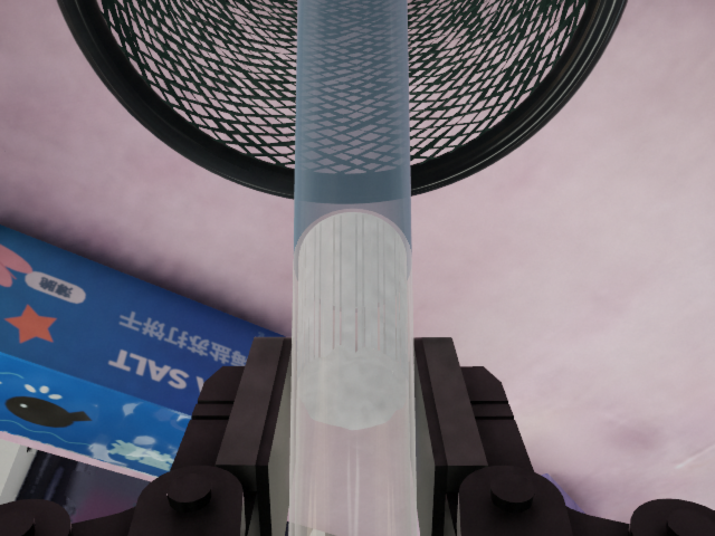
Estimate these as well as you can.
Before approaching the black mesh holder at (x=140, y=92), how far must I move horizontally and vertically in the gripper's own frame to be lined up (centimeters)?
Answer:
The sideways and vertical offset from the gripper's axis to the black mesh holder at (x=140, y=92) is 3.6 centimeters left and 4.8 centimeters up.
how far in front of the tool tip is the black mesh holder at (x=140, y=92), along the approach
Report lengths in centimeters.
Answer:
Something like 2.3 centimeters.
